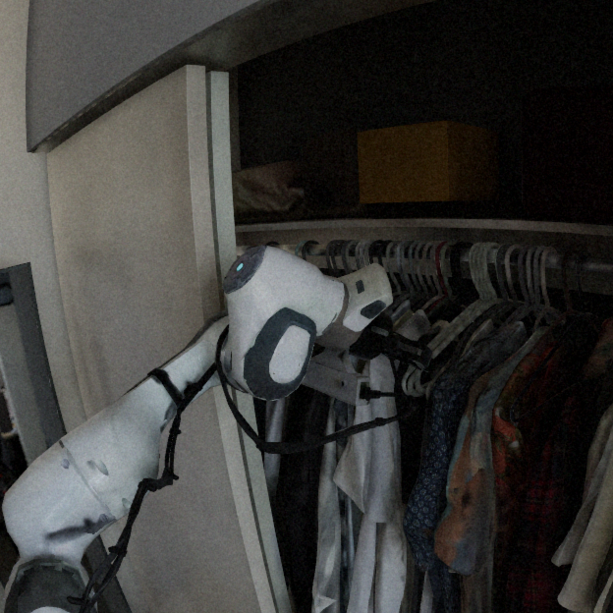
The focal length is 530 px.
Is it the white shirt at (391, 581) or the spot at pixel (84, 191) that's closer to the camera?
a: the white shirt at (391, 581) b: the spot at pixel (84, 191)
a

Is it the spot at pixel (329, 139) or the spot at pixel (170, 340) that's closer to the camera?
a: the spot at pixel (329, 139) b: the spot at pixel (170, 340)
b

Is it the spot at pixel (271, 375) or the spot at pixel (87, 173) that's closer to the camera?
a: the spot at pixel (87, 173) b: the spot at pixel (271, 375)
b

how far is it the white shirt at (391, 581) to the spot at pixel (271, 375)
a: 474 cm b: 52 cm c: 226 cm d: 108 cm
b

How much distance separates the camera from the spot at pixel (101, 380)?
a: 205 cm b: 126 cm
b

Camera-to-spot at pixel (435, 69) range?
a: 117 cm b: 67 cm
a

